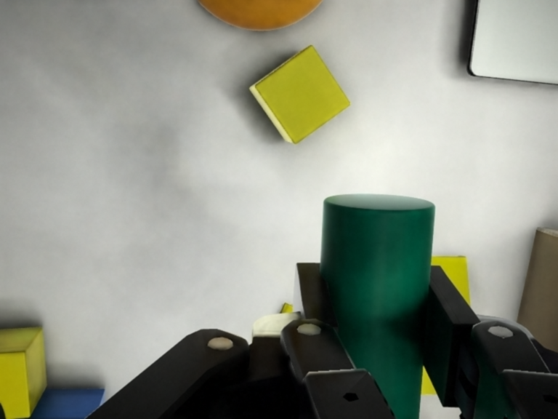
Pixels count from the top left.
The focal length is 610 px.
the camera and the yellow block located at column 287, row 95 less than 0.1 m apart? No
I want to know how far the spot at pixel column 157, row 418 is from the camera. 0.097 m
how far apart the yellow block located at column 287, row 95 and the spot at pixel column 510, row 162 0.123 m
